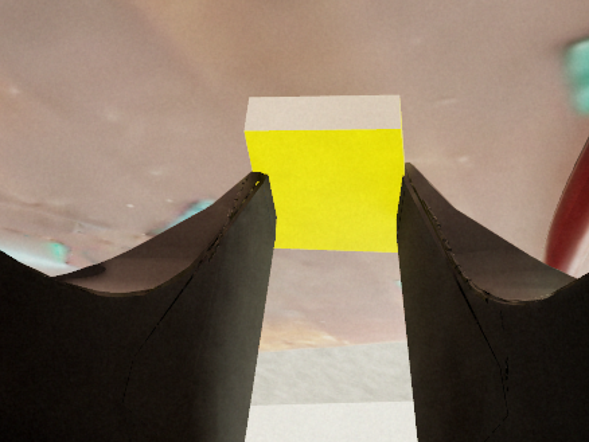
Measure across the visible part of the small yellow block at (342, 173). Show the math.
Physical size ~ 3.0 cm
Edge pixels: (267, 173), (404, 173)
Size in pixels = 404 - 267 = 137 px
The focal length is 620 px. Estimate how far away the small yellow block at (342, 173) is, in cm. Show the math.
Distance from the camera = focal length * physical size / size in pixels = 620 * 3.0 / 137 = 13.6 cm
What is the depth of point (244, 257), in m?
0.113
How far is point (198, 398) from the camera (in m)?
0.087
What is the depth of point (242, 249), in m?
0.112
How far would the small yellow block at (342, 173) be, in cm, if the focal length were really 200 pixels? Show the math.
Distance from the camera = focal length * physical size / size in pixels = 200 * 3.0 / 137 = 4.4 cm
